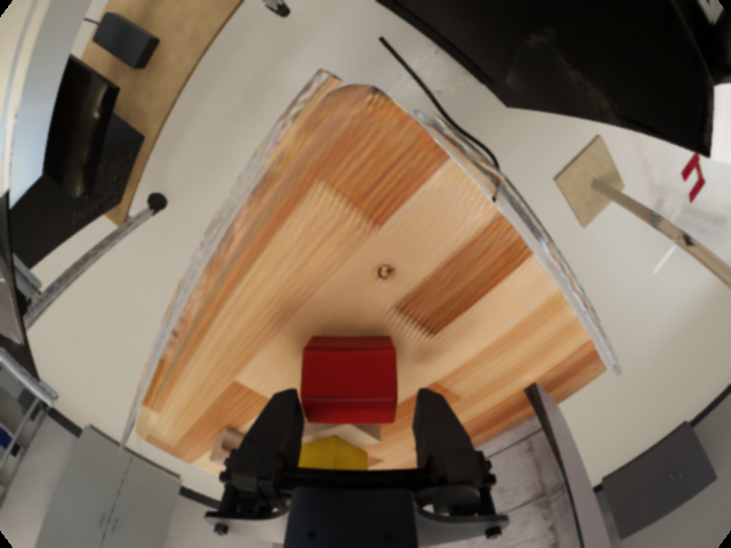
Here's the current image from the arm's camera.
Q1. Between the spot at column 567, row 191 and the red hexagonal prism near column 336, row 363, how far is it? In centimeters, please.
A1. 75

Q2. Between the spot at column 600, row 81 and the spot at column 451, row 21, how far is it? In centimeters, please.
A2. 25

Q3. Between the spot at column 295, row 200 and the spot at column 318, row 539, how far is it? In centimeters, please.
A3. 11

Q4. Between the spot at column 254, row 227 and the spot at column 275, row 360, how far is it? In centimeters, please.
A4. 8

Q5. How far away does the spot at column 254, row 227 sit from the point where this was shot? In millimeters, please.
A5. 119

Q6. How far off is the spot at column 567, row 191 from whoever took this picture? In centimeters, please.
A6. 62

